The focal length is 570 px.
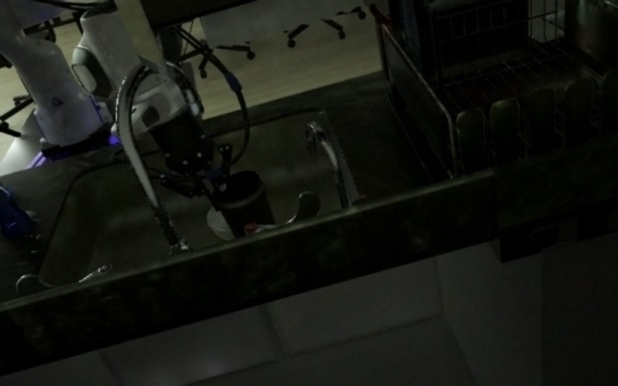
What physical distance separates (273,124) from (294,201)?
16.7cm

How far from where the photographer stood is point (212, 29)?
0.703 metres

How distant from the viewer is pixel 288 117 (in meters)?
1.182

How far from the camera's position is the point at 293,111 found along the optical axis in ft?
3.860

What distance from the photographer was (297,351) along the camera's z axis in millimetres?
1641

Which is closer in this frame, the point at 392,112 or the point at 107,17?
the point at 107,17

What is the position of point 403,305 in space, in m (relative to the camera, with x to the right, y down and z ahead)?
(0.265, 0.316, 1.603)

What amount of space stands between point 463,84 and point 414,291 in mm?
690

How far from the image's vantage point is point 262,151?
121.2cm

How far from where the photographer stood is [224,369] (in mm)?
1636

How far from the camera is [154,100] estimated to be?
0.826 meters

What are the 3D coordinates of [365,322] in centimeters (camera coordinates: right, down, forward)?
(16.0, 36.9, 161.8)

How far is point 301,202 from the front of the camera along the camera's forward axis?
2.375 feet

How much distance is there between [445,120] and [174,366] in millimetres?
1059

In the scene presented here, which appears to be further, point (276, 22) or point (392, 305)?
point (392, 305)

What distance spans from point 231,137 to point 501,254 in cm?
63.5

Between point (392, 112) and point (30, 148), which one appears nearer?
point (392, 112)
